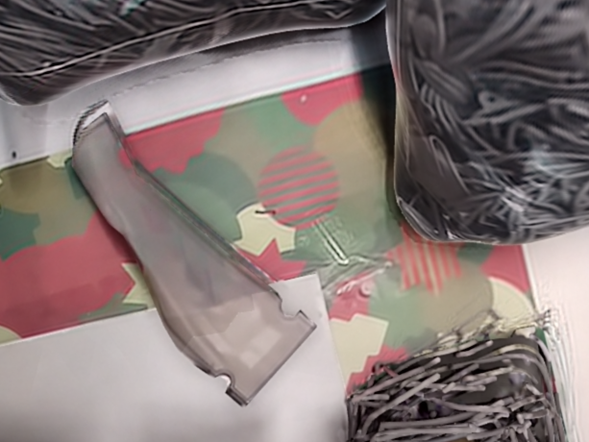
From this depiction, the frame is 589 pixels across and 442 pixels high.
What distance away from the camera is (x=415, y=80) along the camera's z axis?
108 mm

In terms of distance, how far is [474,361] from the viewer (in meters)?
0.179

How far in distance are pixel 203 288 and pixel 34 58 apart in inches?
4.47

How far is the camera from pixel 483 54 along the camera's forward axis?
8.6cm

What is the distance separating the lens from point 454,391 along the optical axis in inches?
6.80

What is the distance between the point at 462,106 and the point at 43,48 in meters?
0.140

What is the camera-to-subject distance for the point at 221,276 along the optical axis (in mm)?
193

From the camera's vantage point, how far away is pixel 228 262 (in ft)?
0.628

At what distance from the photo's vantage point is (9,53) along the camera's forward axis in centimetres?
13.8

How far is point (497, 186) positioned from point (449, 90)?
3.4 cm

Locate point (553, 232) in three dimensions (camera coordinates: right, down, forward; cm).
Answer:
(8.7, 0.3, 12.2)

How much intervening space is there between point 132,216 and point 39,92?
64mm

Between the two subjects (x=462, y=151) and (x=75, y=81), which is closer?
(x=462, y=151)

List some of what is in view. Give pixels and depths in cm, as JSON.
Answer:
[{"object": "translucent grey strip", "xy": [208, 311], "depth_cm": 19.6}]

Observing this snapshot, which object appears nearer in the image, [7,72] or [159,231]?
[7,72]

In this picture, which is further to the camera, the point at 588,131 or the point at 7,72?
the point at 7,72

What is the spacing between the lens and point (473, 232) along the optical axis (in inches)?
5.50

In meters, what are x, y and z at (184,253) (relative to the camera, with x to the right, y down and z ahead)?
(-0.050, 0.014, 0.193)
